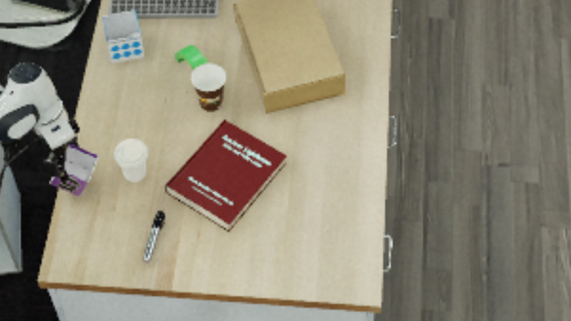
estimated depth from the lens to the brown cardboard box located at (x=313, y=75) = 3.11 m.
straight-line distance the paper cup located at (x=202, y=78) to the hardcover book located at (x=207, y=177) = 0.29 m.
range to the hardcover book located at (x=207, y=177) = 3.00 m.
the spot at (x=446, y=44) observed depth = 4.39 m.
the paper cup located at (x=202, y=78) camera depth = 3.14 m.
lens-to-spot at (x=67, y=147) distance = 2.89 m.
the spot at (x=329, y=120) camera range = 3.14 m.
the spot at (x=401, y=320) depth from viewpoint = 3.79 m.
